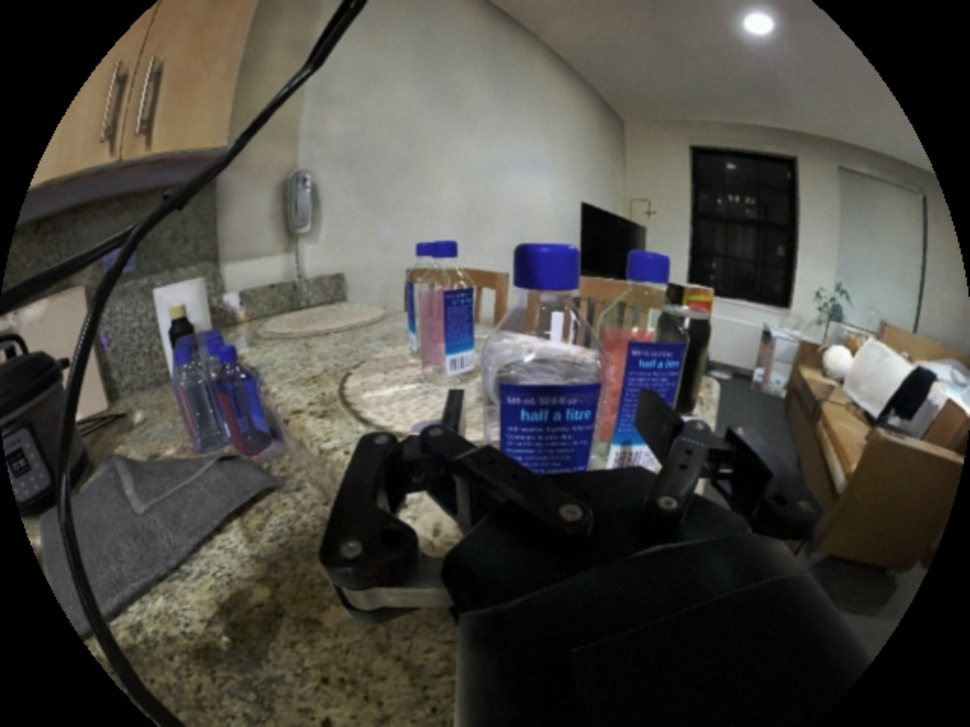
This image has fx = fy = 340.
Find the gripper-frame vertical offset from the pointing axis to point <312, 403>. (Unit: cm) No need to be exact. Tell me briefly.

10 centimeters down in the tool frame.

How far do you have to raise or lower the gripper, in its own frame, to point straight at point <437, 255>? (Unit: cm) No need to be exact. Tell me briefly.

A correction of 7 centimeters up.

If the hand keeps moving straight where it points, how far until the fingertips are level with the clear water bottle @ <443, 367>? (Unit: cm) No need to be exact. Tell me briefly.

The clear water bottle @ <443, 367>: 22 centimeters.

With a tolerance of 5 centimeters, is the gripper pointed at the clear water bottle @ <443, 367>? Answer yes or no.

No.

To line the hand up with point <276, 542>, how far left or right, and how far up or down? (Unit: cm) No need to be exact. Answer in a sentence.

Shift it 27 centimeters left and 22 centimeters down.

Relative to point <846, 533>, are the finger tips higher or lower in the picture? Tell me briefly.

The finger tips are higher in the picture.

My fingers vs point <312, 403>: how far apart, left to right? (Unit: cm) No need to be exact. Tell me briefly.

About 25 centimeters left, I think.

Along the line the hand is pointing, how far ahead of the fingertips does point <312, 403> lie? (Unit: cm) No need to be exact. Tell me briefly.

19 centimeters or so.

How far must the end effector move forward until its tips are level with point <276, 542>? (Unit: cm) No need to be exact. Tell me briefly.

5 centimeters along the approach axis.

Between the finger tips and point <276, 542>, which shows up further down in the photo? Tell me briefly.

In the photo, point <276, 542> appears further down.

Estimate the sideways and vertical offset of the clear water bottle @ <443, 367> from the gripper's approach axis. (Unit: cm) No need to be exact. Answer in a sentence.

Go 9 centimeters left and 7 centimeters down.

